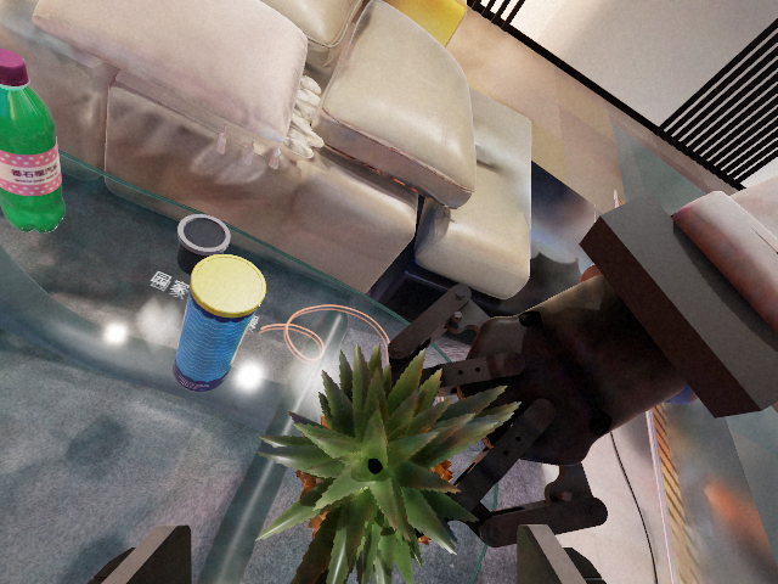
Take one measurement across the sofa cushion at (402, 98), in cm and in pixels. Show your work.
Real size ≈ 36.9 cm
Endpoints: (336, 64), (473, 135)
Size in the image = √((473 − 336)² + (135 − 64)²) = 154 px
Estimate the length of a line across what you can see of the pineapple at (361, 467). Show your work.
Real size ≈ 8.1 cm
Endpoints: (274, 435), (455, 501)
Size in the image = √((455 − 274)² + (501 − 435)²) = 193 px
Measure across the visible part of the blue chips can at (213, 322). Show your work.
Real size ≈ 6.5 cm
Endpoints: (186, 310), (244, 337)
Size in the image = √((244 − 186)² + (337 − 310)²) = 64 px
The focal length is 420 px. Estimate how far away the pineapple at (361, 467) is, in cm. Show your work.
Depth = focal length × real size ÷ size in the image = 420 × 8.1 ÷ 193 = 17.6 cm
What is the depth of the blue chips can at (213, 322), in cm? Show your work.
Depth = focal length × real size ÷ size in the image = 420 × 6.5 ÷ 64 = 42.7 cm
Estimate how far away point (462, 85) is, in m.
1.153
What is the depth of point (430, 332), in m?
0.231
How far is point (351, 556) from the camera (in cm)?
14.2
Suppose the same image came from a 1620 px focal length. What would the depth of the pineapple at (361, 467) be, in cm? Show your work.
Depth = focal length × real size ÷ size in the image = 1620 × 8.1 ÷ 193 = 68.0 cm
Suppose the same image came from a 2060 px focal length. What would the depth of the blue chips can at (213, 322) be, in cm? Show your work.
Depth = focal length × real size ÷ size in the image = 2060 × 6.5 ÷ 64 = 209.2 cm
